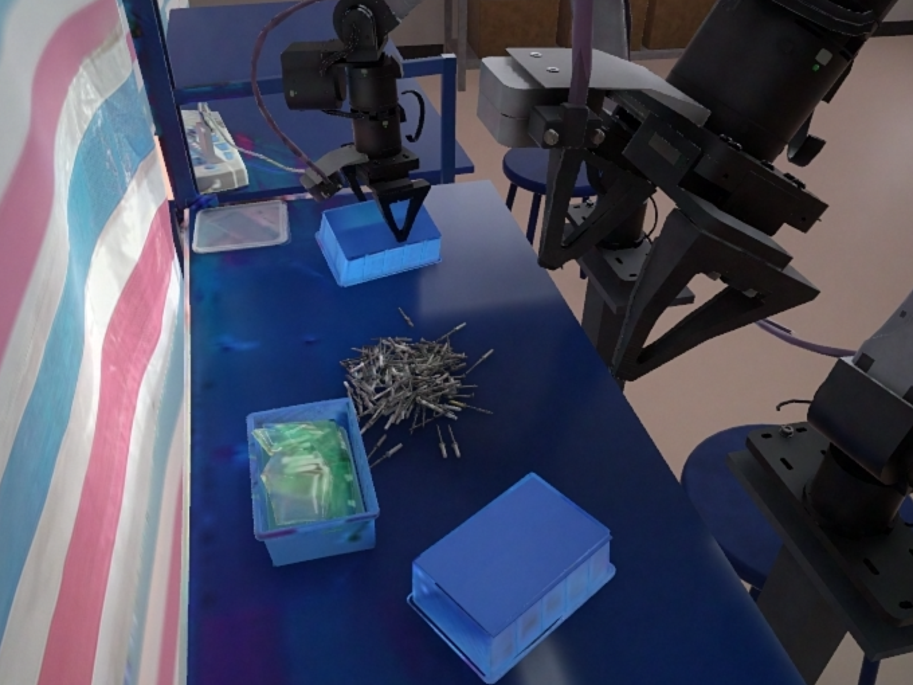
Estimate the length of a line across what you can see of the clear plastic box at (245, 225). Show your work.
Real size ≈ 13.0 cm
Edge pixels: (194, 232), (288, 221)
Size in pixels = √((288 - 194)² + (232 - 221)²) = 95 px
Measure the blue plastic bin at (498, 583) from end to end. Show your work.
Real size ≈ 15.0 cm
Edge pixels: (439, 635), (580, 507)
Size in pixels = √((580 - 439)² + (635 - 507)²) = 190 px
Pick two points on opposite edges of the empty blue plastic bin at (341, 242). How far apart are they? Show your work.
Real size ≈ 10.1 cm
Edge pixels: (369, 200), (388, 275)
Size in pixels = √((388 - 369)² + (275 - 200)²) = 77 px
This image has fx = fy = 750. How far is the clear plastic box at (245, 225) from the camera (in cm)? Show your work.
Depth = focal length · real size / size in pixels = 750 · 13.0 / 95 = 102.6 cm
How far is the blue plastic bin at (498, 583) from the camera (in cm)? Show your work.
Depth = focal length · real size / size in pixels = 750 · 15.0 / 190 = 59.2 cm
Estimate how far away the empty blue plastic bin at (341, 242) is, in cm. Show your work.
Depth = focal length · real size / size in pixels = 750 · 10.1 / 77 = 98.4 cm
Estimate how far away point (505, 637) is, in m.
0.534
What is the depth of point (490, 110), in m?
0.298
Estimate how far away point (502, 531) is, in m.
0.588
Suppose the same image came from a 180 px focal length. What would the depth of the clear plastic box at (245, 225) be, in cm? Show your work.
Depth = focal length · real size / size in pixels = 180 · 13.0 / 95 = 24.6 cm
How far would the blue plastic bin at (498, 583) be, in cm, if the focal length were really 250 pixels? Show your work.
Depth = focal length · real size / size in pixels = 250 · 15.0 / 190 = 19.7 cm
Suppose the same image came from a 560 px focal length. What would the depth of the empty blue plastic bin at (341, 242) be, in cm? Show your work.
Depth = focal length · real size / size in pixels = 560 · 10.1 / 77 = 73.5 cm
